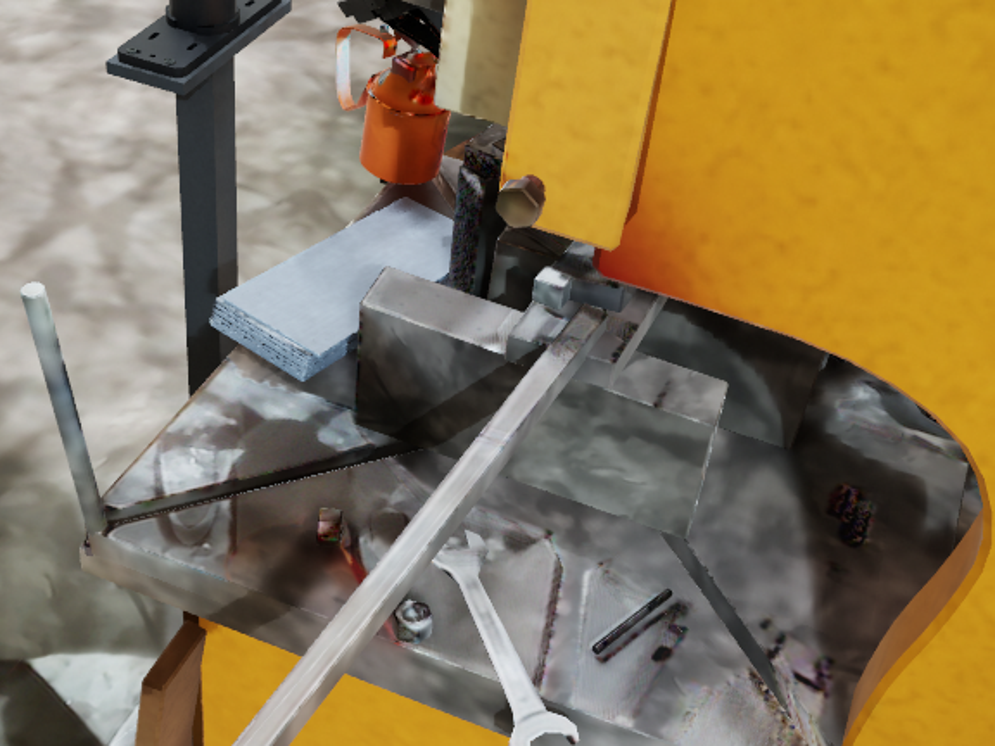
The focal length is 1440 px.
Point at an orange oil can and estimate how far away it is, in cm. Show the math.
Position in the image: (411, 149)
Edges: (375, 27), (412, 184)
Span in pixels = sqrt((412 - 375)^2 + (184 - 27)^2) = 161 px
Actual span ≈ 13.0 cm
Depth = focal length * actual span / span in pixels = 1440 * 13.0 / 161 = 116.3 cm
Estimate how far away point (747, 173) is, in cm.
63.1
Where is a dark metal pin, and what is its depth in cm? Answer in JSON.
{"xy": [598, 648], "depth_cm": 84.8}
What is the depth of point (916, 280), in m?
0.632
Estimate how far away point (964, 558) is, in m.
0.740
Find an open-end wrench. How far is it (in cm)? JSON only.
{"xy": [465, 574], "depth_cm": 88.7}
